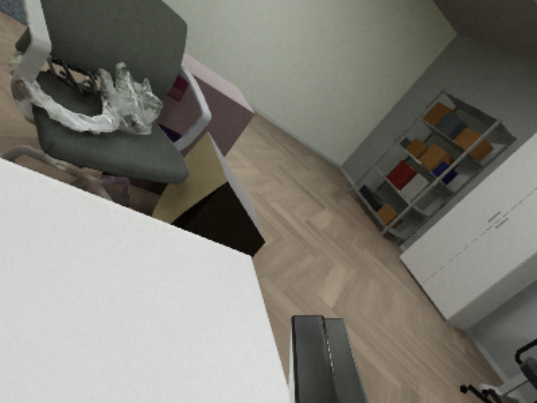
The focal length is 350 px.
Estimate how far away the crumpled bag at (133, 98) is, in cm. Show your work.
Real size ≈ 13.5 cm
Opposite edges: (115, 98), (157, 98)
Apparent size = 157 - 115 = 42 px
Distance = focal length · real size / apparent size = 350 · 13.5 / 42 = 112.5 cm
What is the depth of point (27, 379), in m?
0.222
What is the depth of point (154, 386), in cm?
27.1
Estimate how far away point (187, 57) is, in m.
1.720
